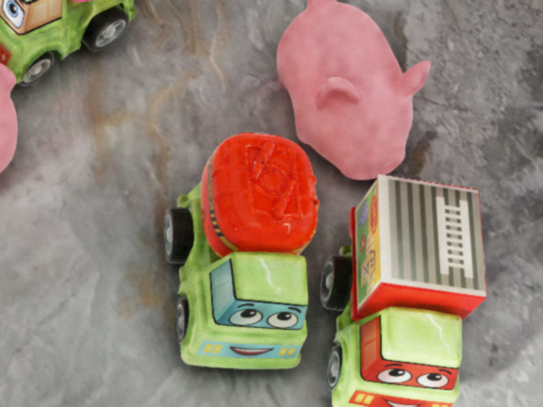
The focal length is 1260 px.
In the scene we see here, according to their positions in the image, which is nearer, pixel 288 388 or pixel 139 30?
pixel 288 388

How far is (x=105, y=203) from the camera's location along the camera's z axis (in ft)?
1.034

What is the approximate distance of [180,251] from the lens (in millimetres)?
302

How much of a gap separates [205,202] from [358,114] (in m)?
0.052

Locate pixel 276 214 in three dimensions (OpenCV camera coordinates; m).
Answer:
(0.001, 0.002, 0.282)

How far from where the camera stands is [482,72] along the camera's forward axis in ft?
1.209

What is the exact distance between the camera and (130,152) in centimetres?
32.4

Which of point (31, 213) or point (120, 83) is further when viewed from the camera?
point (120, 83)

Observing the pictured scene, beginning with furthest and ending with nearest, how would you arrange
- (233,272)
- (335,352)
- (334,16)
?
(334,16)
(335,352)
(233,272)

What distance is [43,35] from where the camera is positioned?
31.3cm

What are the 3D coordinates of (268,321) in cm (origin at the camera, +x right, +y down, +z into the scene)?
(-0.1, 2.7, 28.7)

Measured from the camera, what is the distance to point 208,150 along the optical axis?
33.1 centimetres

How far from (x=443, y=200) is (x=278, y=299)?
47mm

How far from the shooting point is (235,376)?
301 millimetres

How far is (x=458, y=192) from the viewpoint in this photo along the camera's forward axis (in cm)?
29.9

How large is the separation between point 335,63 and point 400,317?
73 millimetres

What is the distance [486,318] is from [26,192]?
12.2cm
